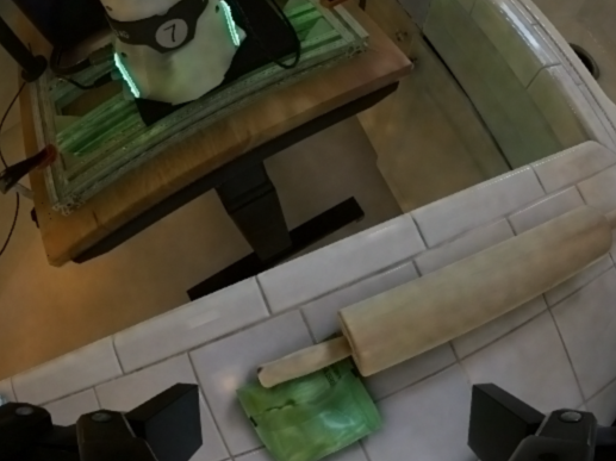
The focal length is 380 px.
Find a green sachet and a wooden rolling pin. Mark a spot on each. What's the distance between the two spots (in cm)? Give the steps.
Green sachet: at (298, 427), depth ≈ 29.2 cm
Wooden rolling pin: at (415, 307), depth ≈ 28.0 cm
Offset across the image ≈ 13.6 cm
Depth offset = 29.2 - 28.0 = 1.2 cm
Total distance = √(offset across the image² + depth offset²) = √(13.6² + 1.2²) = 13.7 cm
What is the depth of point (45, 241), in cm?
43.8
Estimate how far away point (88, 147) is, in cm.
45.9
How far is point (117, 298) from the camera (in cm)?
121.9
